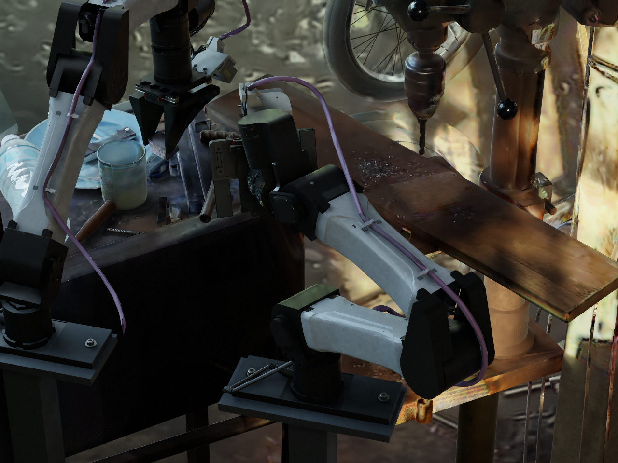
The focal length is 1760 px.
1. For this image, determine the depth of the long brown plank at (495, 239).
A: 2.31 m
B: 1.28 m
A
2. How far is the brown tapered cylinder at (96, 222) from where the picture was taken?
A: 1.30 m
B: 2.56 m
B
3. What's the 3D distance the brown tapered cylinder at (96, 222) to the black ball knob handle at (475, 16)?
A: 0.71 m
B: 0.41 m
A
4. Compute the depth of the dark drill chuck at (425, 94) in camera coordinates.
A: 1.08 m
B: 4.71 m
C: 2.26 m
D: 9.85 m
C
